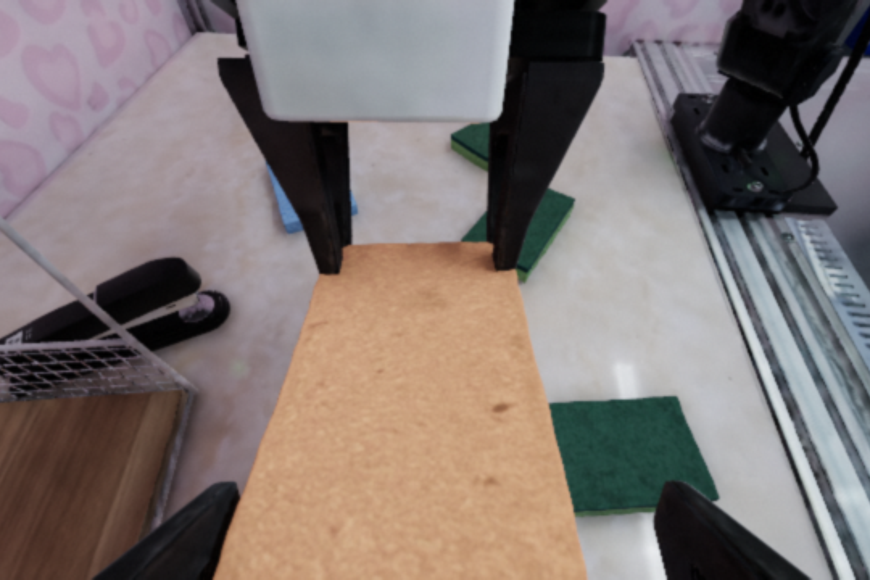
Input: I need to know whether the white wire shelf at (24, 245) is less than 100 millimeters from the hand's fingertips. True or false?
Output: False.
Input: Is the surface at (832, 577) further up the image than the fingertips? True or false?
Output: False.
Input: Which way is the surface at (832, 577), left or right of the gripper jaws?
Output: Right.
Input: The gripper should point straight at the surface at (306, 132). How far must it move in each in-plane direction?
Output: 39 millimeters to the left; 70 millimeters up.
